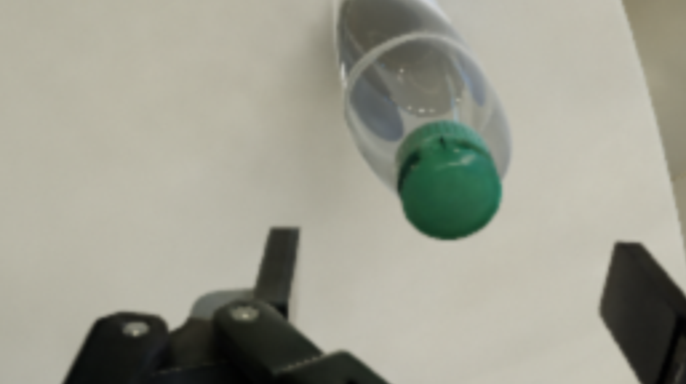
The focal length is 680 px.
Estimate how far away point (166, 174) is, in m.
0.43
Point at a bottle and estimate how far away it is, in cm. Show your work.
Position in the image: (385, 49)
Opposite edges: (341, 84), (480, 59)
Apparent size = √((480 - 341)² + (84 - 59)²) = 141 px
Actual size ≈ 4.7 cm
Distance = focal length · actual size / apparent size = 680 · 4.7 / 141 = 22.7 cm
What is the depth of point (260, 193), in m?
0.44
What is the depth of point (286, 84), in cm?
39.9
